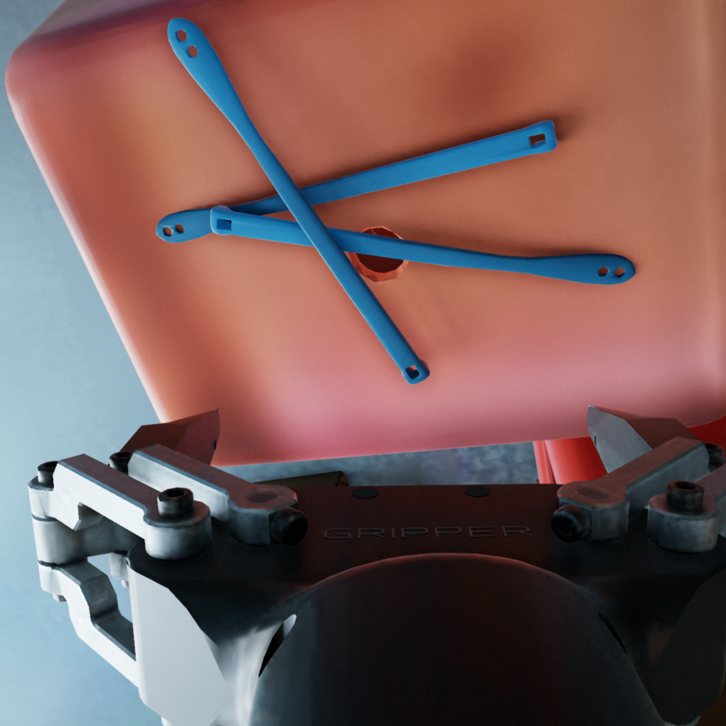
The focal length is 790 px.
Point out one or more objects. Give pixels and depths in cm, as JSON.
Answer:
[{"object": "blue strip", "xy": [219, 89], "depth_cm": 23.9}]

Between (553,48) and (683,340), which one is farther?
(683,340)

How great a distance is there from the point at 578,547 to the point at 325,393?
193 millimetres

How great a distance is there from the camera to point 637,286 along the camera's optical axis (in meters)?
0.260

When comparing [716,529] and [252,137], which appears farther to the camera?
[252,137]

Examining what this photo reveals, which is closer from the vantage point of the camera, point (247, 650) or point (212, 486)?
point (247, 650)

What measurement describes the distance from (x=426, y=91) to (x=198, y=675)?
0.605ft

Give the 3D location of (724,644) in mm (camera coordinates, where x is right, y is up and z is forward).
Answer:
(55, -43, 120)

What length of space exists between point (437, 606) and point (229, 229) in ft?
0.665

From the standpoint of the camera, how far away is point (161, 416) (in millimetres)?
332

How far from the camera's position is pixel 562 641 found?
8.0cm

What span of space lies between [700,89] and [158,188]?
0.572 feet

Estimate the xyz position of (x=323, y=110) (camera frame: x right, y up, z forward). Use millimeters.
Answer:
(-13, 79, 248)

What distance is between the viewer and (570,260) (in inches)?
10.03

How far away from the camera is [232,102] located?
240mm

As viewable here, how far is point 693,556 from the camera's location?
117mm

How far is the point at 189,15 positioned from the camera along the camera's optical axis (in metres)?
0.242

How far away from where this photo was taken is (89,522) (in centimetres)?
14.5
